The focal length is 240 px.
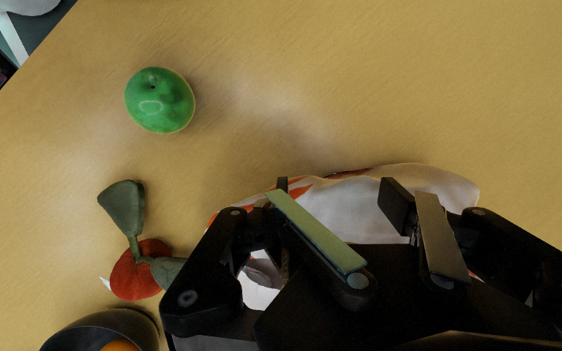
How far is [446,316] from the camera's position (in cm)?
6.5

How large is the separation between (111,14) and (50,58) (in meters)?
0.108

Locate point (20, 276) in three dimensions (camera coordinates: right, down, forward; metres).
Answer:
(-0.431, 0.166, 0.391)

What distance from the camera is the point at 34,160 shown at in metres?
0.360

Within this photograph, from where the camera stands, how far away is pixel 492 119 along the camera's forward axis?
357 millimetres

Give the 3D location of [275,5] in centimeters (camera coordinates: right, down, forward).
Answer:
(-0.8, -23.7, 32.9)

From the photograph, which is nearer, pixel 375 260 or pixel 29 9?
pixel 375 260

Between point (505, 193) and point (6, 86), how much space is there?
772 millimetres

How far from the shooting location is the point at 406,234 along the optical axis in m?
0.132

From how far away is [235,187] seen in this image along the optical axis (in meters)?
0.370

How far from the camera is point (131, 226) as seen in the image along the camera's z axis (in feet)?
1.096

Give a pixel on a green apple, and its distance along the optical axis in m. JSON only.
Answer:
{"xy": [168, 96], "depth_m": 0.276}

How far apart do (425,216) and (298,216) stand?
0.164 ft

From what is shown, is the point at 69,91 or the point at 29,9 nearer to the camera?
the point at 69,91

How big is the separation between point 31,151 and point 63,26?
0.620 feet

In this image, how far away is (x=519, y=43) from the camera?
1.116 ft

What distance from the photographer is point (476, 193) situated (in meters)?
0.271
